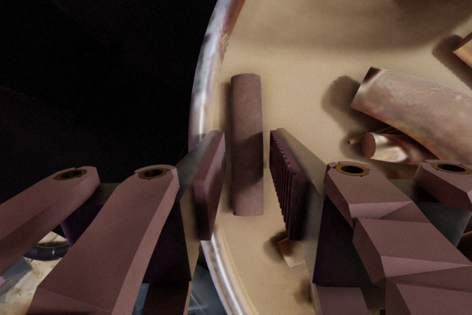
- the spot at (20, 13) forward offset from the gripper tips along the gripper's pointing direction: 202 mm
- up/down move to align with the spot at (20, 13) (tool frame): Up by 106 mm
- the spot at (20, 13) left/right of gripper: Left
